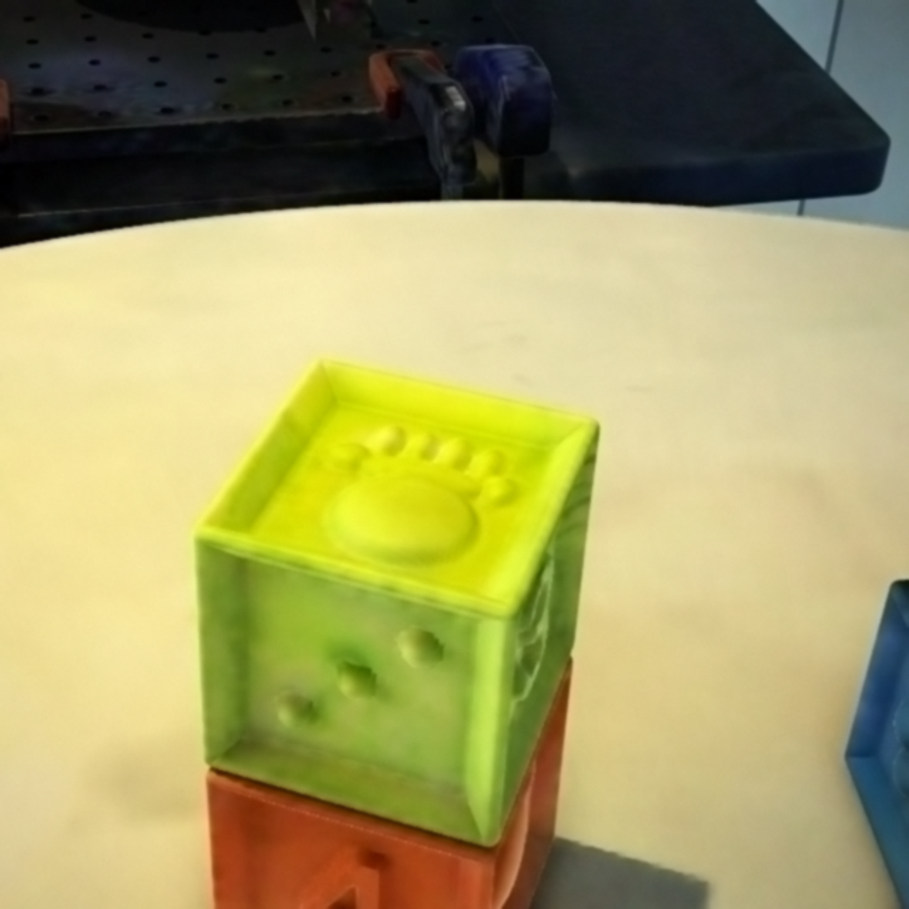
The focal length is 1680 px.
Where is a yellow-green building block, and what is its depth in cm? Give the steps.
Location: (399, 682)
Endpoints: (335, 803), (429, 382)
Span in the image = sqrt((429 - 335)^2 + (803 - 382)^2) = 431 px
True span ≈ 7.5 cm
Depth = focal length * true span / span in the image = 1680 * 7.5 / 431 = 29.2 cm
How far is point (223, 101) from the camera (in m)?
0.70
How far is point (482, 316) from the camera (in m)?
0.53
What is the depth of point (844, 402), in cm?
49.6
